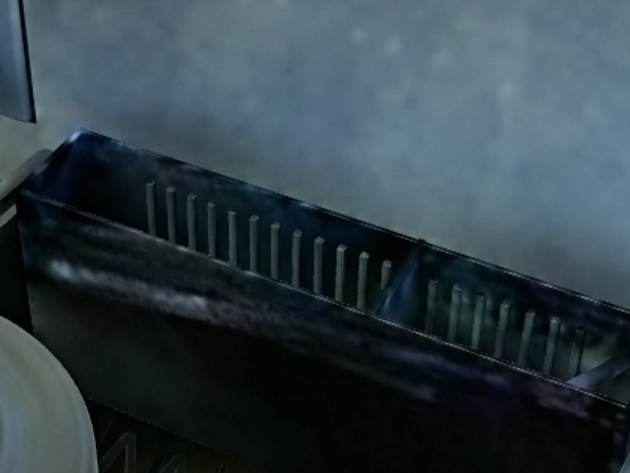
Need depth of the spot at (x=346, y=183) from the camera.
0.632 m.
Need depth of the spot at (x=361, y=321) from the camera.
0.541 m.
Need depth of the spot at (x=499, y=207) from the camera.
0.602 m.
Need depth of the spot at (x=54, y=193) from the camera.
0.618 m.
